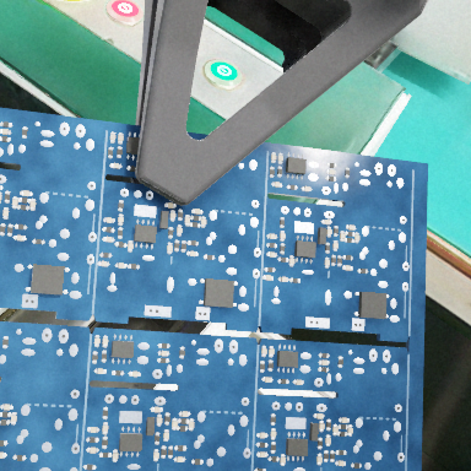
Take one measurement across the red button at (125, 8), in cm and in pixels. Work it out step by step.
True size ≈ 1.5 cm
Opposite edges: (111, 8), (137, 8)
Apparent size = 137 - 111 = 26 px
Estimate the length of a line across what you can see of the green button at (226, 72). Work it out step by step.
True size ≈ 1.6 cm
Opposite edges: (211, 65), (236, 77)
Apparent size = √((236 - 211)² + (77 - 65)²) = 28 px
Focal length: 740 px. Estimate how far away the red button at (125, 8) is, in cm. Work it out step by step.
Distance from the camera = focal length × true size / apparent size = 740 × 1.5 / 26 = 42.7 cm
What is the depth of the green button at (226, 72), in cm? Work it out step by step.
Distance from the camera = focal length × true size / apparent size = 740 × 1.6 / 28 = 42.3 cm
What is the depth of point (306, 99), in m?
0.182
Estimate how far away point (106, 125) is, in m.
0.182
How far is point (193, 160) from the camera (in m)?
0.179
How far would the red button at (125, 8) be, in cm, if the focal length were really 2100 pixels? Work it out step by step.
Distance from the camera = focal length × true size / apparent size = 2100 × 1.5 / 26 = 121.2 cm
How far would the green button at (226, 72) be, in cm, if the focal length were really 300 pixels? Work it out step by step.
Distance from the camera = focal length × true size / apparent size = 300 × 1.6 / 28 = 17.1 cm
